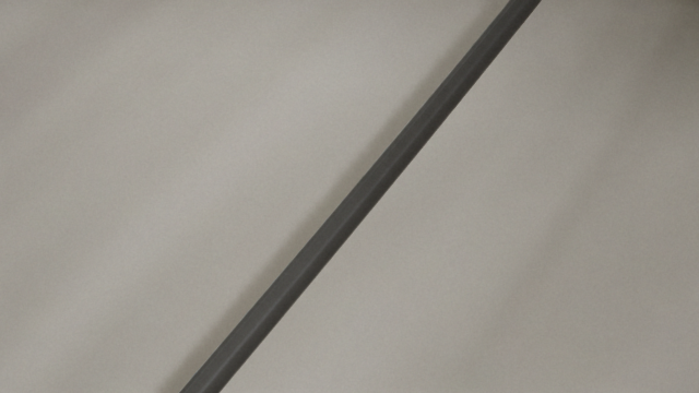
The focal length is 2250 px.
Along the camera's viewing axis, the point at (255, 24) is 646 mm out.
The depth of the point at (568, 229) is 546 mm.
The distance between the lens and the glue gun cable near (393, 154) is 507 mm.
The picture puts the point at (472, 166) at a depth of 574 mm.
